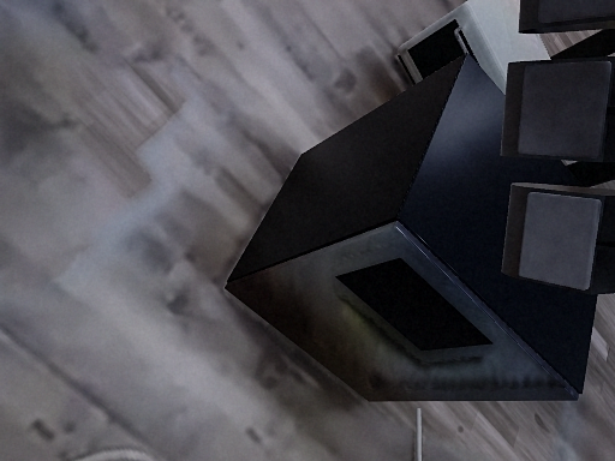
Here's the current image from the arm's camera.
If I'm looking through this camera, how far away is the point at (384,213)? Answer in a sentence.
The point at (384,213) sits 716 mm from the camera.

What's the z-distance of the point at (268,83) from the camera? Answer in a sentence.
Seen from the camera, the point at (268,83) lies at a depth of 1240 mm.

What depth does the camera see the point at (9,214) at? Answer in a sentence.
From where the picture was taken, the point at (9,214) is about 858 mm away.

